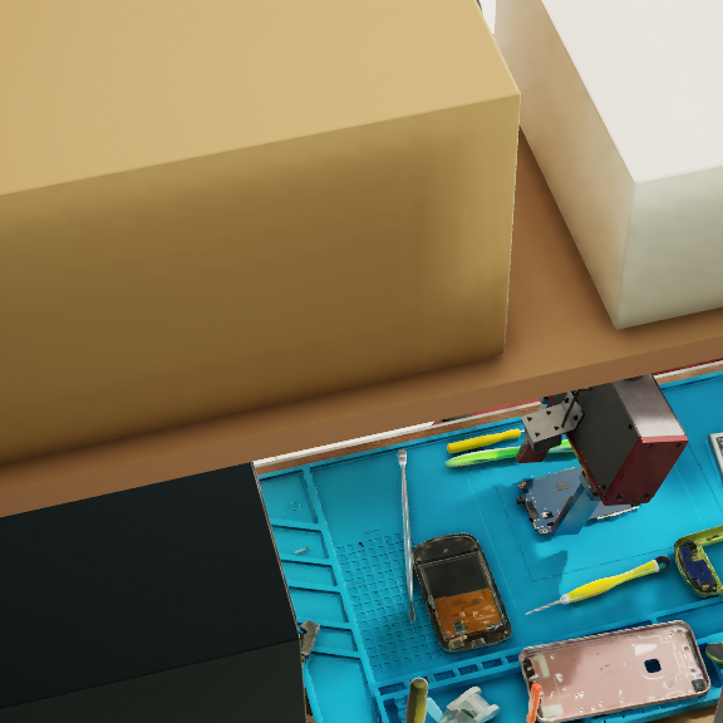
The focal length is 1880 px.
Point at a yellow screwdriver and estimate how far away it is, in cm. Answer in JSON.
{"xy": [629, 575], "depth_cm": 150.5}
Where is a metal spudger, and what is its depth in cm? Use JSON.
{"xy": [406, 517], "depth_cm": 154.8}
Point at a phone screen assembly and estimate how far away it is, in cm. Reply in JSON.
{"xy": [460, 613], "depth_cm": 148.8}
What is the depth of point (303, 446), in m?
0.797
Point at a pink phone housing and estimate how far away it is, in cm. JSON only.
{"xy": [600, 687], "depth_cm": 143.9}
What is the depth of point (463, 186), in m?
0.725
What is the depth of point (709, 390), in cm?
163.8
